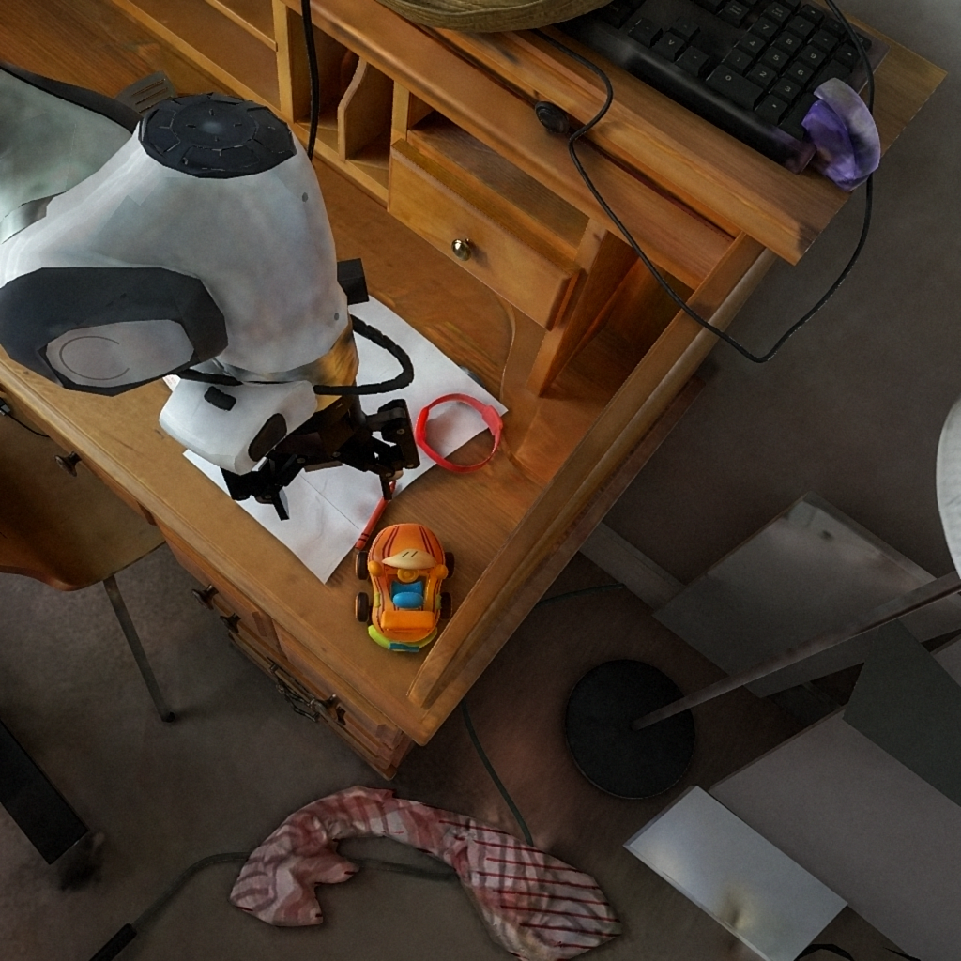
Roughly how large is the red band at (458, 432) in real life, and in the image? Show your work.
True size ≈ 9.0 cm
Edge pixels: (419, 414), (496, 449)
Size in the image = √((496 - 419)² + (449 - 414)²) = 85 px
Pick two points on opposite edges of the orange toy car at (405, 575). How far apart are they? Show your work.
True size ≈ 12.1 cm
Edge pixels: (405, 523), (405, 651)
Size in the image = 651 - 523 = 128 px
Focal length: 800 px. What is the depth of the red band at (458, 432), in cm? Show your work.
Distance = focal length · true size / size in the image = 800 · 9.0 / 85 = 84.7 cm
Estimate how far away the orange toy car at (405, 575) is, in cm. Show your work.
Distance = focal length · true size / size in the image = 800 · 12.1 / 128 = 75.6 cm
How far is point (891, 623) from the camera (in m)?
1.07
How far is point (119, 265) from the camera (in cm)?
38.2
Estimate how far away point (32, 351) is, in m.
0.39
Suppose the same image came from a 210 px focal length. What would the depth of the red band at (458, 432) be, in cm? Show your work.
Distance = focal length · true size / size in the image = 210 · 9.0 / 85 = 22.2 cm
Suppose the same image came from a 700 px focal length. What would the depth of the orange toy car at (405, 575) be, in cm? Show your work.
Distance = focal length · true size / size in the image = 700 · 12.1 / 128 = 66.2 cm
